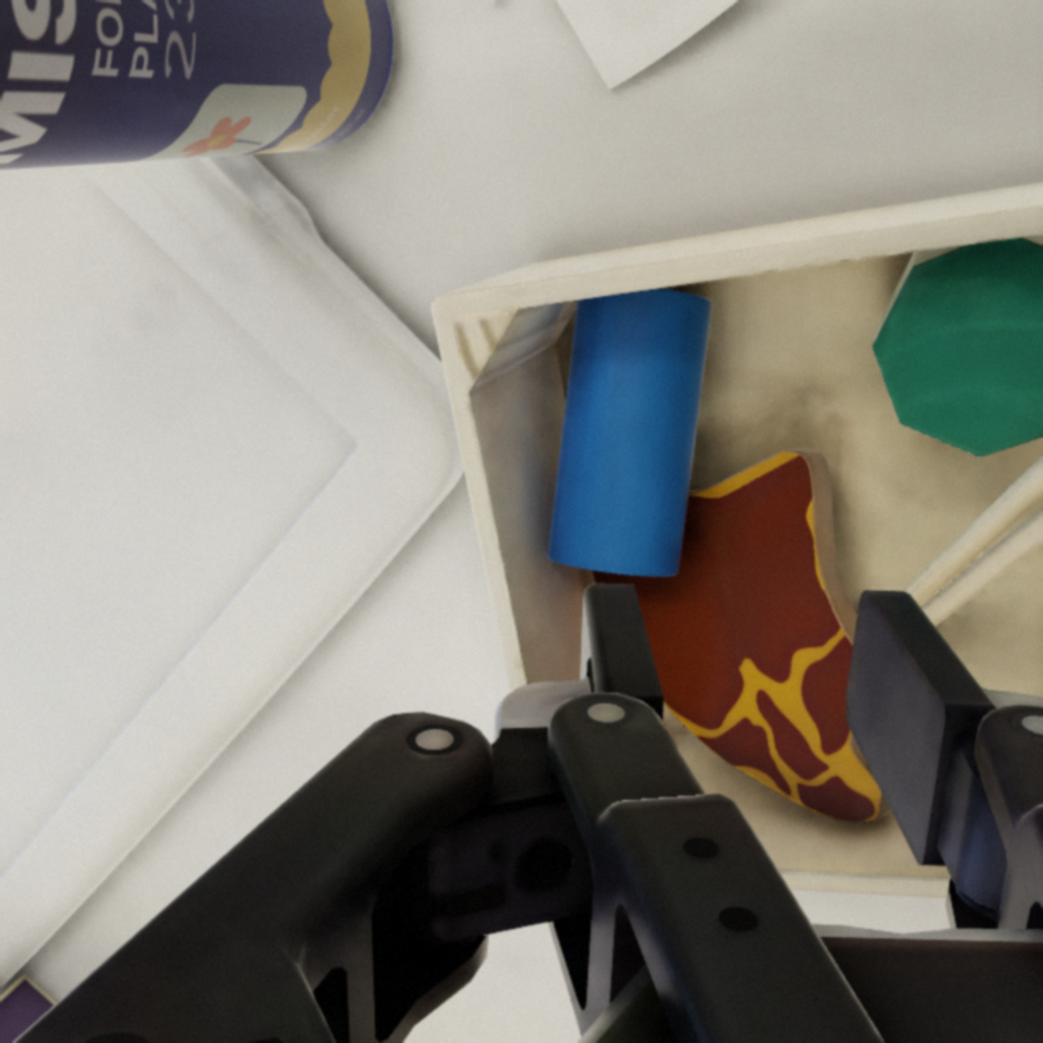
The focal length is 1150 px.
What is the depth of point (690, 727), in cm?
27.1
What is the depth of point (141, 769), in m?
0.363
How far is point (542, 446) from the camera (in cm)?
26.7
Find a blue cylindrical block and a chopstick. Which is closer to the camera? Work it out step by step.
Blue cylindrical block: pixel (644, 465), depth ≈ 24.5 cm
Chopstick: pixel (986, 523), depth ≈ 21.8 cm
Depths: 21.8 < 24.5
Answer: chopstick
